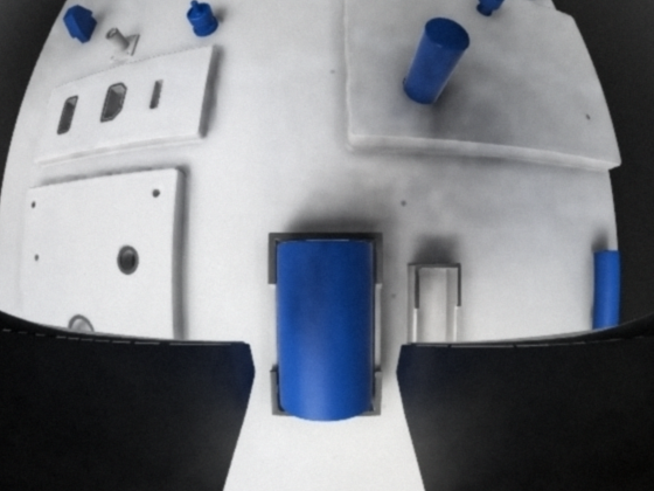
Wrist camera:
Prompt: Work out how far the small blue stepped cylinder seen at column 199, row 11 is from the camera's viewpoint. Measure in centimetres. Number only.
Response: 12.2

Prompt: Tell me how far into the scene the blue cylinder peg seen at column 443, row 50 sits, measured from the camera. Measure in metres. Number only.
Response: 0.084

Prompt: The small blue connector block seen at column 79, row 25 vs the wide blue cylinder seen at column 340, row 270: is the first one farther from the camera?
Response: yep

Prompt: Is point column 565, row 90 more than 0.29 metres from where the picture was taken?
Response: nope

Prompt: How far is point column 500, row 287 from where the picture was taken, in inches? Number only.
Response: 4.9

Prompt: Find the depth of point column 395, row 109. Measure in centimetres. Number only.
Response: 11.8

